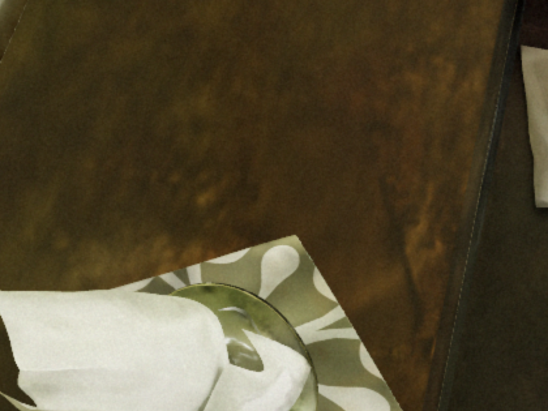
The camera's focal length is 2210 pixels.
What's the distance from my viewpoint to the white tissue at (161, 351) (meters)? Return JSON.

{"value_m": 0.86}

What's the distance from my viewpoint to the spot at (312, 231) (meters)? Return JSON.

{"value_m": 1.15}

What's the distance from my viewpoint to the spot at (402, 114) (meters)? Return JSON.

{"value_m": 1.22}

What's the distance from my viewpoint to the spot at (342, 34) (meters)? Return JSON.

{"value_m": 1.26}

